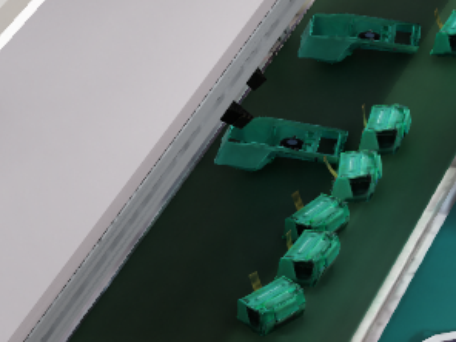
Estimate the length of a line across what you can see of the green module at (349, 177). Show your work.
True size ≈ 7.2 cm
Edge pixels: (331, 181), (381, 172)
Size in the image = √((381 - 331)² + (181 - 172)²) = 51 px
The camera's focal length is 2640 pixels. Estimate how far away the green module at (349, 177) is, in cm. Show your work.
Distance from the camera = focal length · true size / size in the image = 2640 · 7.2 / 51 = 372.7 cm
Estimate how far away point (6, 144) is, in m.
3.00
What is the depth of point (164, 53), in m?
3.12
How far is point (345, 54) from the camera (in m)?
4.12
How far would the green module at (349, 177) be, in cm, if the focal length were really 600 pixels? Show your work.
Distance from the camera = focal length · true size / size in the image = 600 · 7.2 / 51 = 84.7 cm
